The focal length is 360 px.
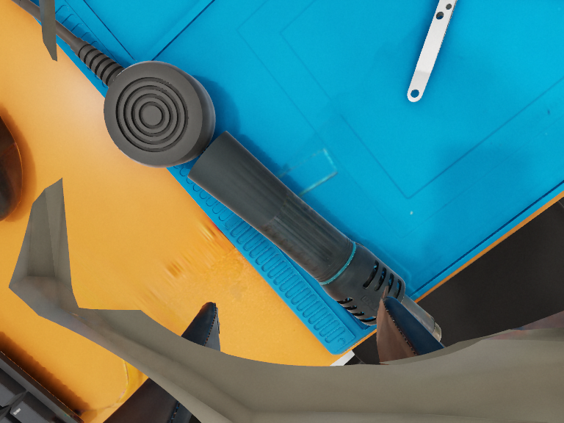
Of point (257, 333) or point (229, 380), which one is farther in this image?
point (257, 333)

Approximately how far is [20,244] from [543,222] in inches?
25.36

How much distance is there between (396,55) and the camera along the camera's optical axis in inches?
8.45

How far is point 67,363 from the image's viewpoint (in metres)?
0.262

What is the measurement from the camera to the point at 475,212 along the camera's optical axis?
0.235 metres

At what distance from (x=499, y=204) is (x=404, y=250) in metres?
0.068

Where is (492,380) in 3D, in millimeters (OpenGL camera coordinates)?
(10, -8, -17)

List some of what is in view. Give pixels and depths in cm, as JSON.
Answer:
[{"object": "silver perforated tweezers", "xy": [421, 77], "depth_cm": 21.2}]

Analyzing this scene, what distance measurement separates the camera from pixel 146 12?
210 mm

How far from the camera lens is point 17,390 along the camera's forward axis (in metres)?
0.246

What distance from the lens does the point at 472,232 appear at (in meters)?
0.238

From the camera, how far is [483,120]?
222 mm

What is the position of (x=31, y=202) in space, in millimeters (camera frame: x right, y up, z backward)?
(-166, 6, -237)

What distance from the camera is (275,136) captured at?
0.737 feet

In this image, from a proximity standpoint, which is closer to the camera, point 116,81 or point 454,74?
point 116,81

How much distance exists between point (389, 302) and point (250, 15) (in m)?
0.185

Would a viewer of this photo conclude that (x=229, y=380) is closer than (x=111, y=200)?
Yes

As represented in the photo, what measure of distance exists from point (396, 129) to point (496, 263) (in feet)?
1.440
